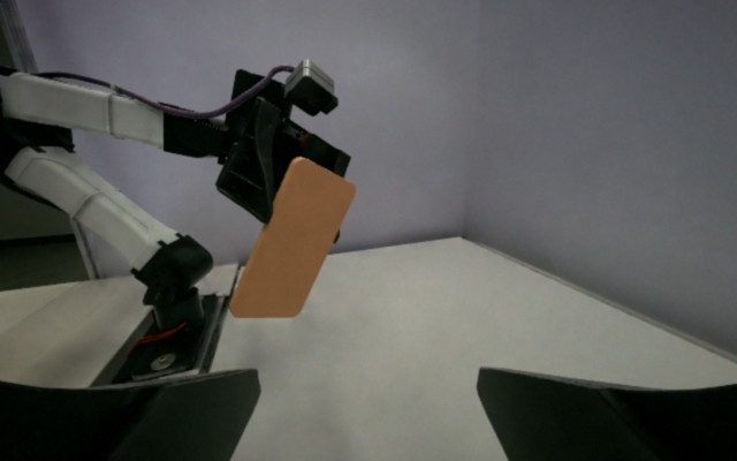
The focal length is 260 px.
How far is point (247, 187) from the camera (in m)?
0.26
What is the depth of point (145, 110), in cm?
32.6
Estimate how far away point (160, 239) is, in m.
0.39
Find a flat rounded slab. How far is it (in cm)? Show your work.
Pixel: (301, 249)
Opposite edges: (261, 317), (326, 169)
Size in pixels = √((326 - 261)² + (317 - 169)²) = 162 px
Physical size ≈ 15.9 cm
Depth = focal length × physical size / size in pixels = 260 × 15.9 / 162 = 25.5 cm
